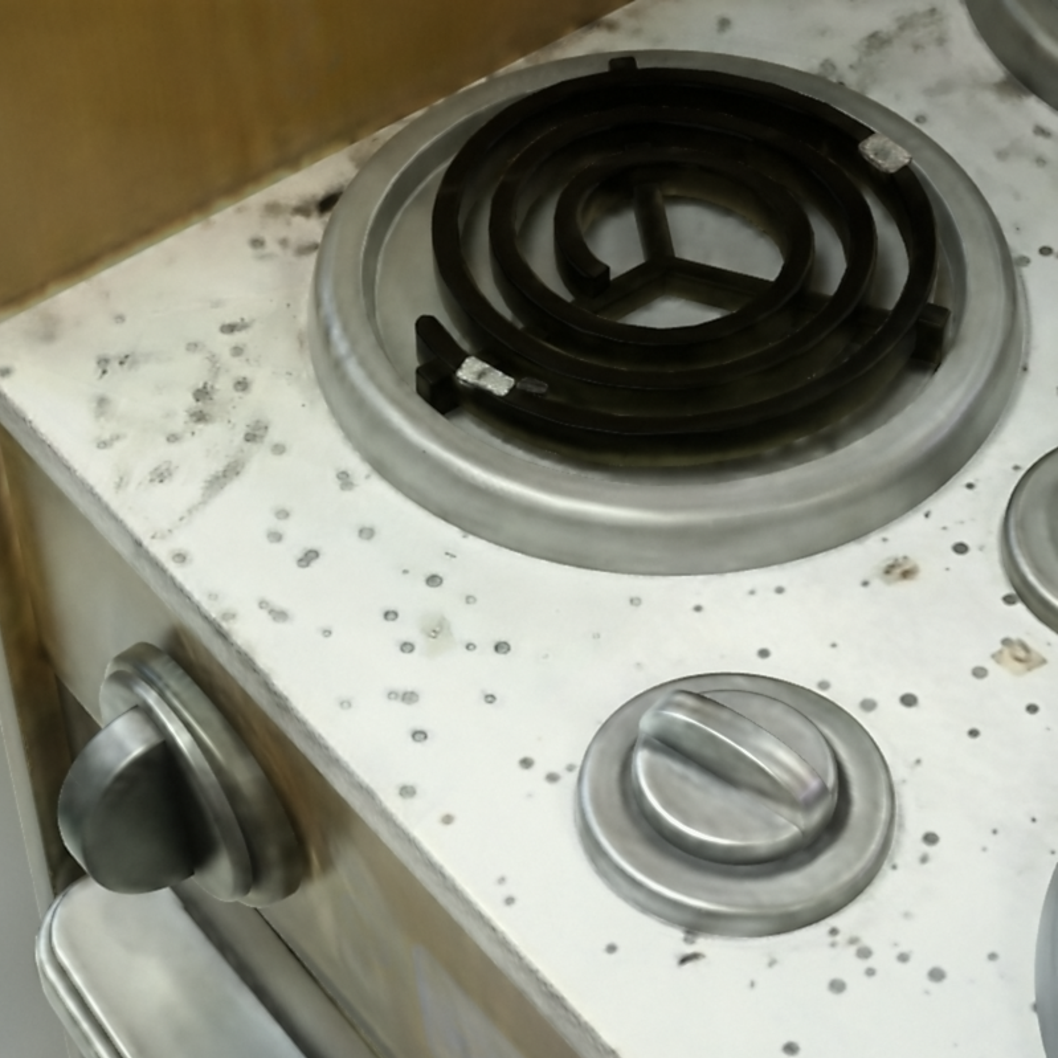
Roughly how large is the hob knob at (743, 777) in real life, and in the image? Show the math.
Physical span ≈ 3.4 cm
Edges: (631, 777), (836, 777)
Apparent span = 836 - 631 = 205 px
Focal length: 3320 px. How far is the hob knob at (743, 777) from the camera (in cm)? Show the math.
Distance = focal length · physical span / apparent span = 3320 · 3.4 / 205 = 55.1 cm
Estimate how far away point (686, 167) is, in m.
0.639
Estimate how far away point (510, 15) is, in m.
0.678
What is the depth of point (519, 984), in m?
0.551
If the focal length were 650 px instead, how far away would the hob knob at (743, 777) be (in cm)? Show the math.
Distance = focal length · physical span / apparent span = 650 · 3.4 / 205 = 10.8 cm
